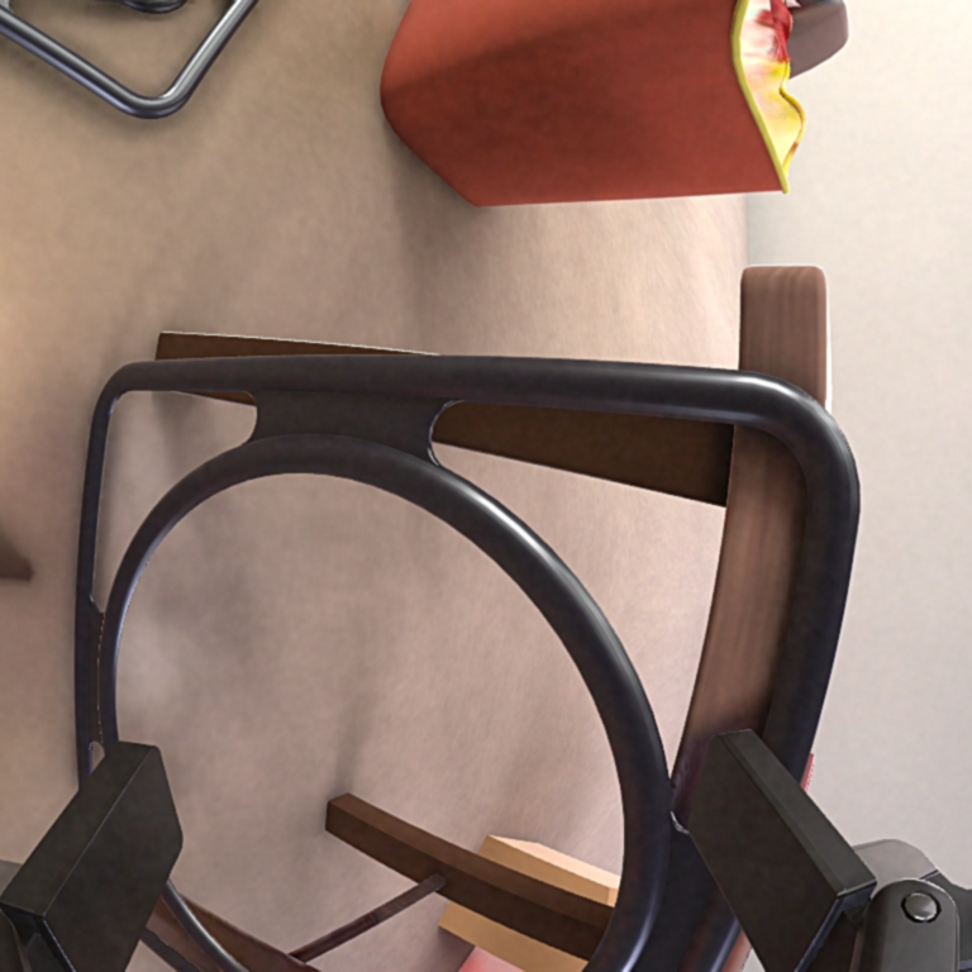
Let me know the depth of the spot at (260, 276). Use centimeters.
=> 35.1cm
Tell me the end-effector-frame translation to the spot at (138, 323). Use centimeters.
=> 15.2cm to the left; 9.9cm up; 22.0cm forward
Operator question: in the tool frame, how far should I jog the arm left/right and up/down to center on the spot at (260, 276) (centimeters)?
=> 9.9cm to the left; 13.1cm up
